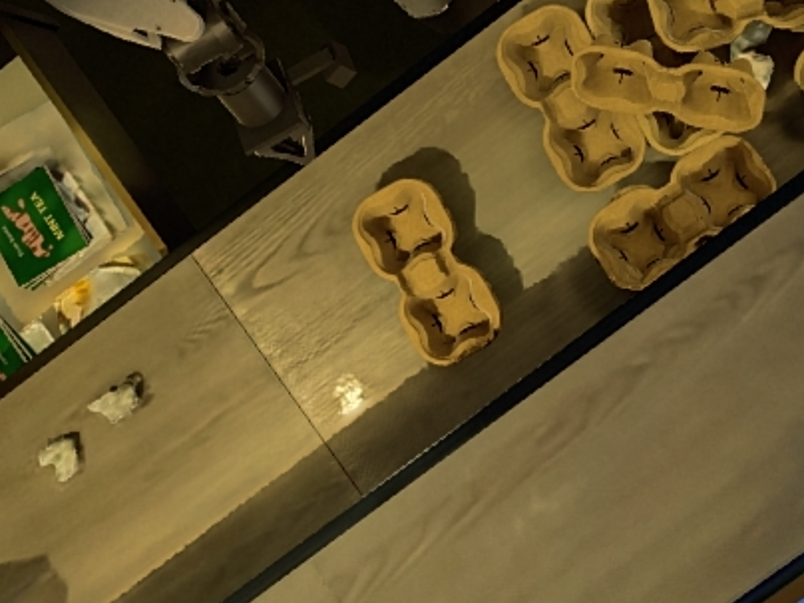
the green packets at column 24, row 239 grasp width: 0.12 m
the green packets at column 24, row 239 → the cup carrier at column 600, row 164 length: 0.80 m
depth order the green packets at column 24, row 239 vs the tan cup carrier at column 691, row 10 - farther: the green packets
